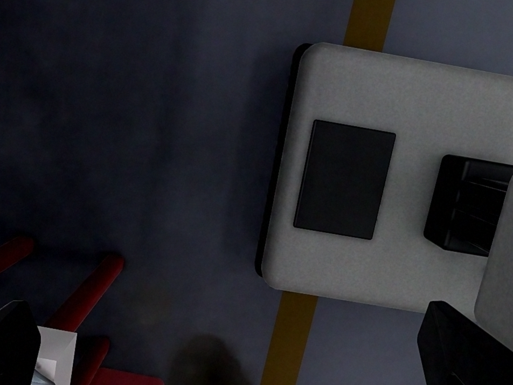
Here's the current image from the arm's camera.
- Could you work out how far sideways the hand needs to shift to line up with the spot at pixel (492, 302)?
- right by 0.237 m
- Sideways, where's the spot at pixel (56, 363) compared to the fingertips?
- left by 0.191 m
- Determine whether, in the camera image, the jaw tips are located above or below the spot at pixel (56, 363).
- above
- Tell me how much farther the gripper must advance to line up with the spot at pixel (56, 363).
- 0.217 m
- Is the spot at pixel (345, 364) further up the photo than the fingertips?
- no
